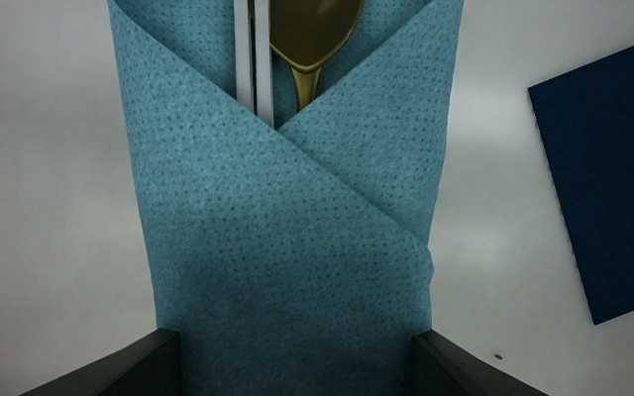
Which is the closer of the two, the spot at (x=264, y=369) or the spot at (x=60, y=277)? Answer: The spot at (x=264, y=369)
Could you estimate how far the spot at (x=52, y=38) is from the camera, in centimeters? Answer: About 25.4 centimetres
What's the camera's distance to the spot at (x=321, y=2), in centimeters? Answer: About 9.5 centimetres
